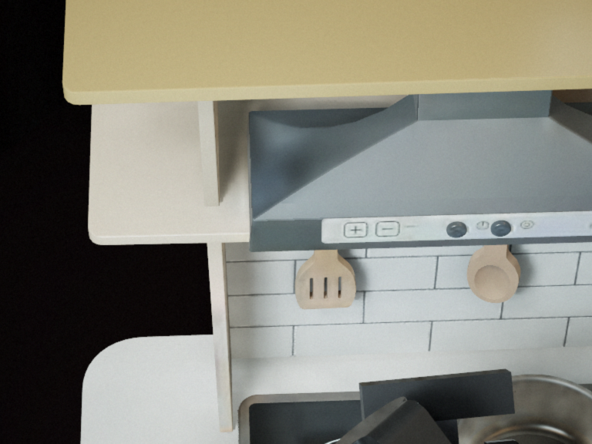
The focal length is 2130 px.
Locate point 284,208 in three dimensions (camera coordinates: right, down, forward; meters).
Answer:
(-0.007, -0.008, 1.264)

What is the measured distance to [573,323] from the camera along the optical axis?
1.534m

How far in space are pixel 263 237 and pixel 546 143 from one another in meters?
0.178

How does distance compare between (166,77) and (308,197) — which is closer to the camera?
(166,77)

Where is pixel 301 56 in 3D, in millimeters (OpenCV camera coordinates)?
(3, -93, 1191)

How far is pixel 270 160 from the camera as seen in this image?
1287 millimetres

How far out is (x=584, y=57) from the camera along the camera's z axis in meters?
1.189

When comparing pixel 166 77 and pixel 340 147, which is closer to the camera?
pixel 166 77

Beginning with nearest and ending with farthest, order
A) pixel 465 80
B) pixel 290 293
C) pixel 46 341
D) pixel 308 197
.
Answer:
pixel 465 80 < pixel 308 197 < pixel 290 293 < pixel 46 341

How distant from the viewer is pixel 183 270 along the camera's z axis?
230.1cm

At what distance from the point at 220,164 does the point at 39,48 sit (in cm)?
107.6

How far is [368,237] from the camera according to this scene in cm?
128.1

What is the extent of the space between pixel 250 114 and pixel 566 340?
0.357 m

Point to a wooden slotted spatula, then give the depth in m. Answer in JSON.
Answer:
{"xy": [324, 267], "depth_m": 1.435}

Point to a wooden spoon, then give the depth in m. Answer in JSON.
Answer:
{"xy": [489, 261], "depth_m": 1.439}

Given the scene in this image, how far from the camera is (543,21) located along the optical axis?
1.208 m

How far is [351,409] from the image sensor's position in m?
1.519

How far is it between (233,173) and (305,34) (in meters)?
0.142

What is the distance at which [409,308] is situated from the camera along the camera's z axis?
4.965 feet
